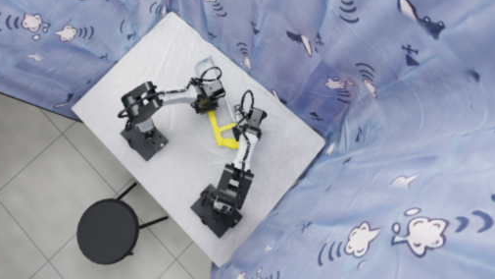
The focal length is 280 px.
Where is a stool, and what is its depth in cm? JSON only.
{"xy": [104, 236], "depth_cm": 145.2}
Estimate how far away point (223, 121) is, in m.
1.303
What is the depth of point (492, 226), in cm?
32.4
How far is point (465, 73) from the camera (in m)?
0.511
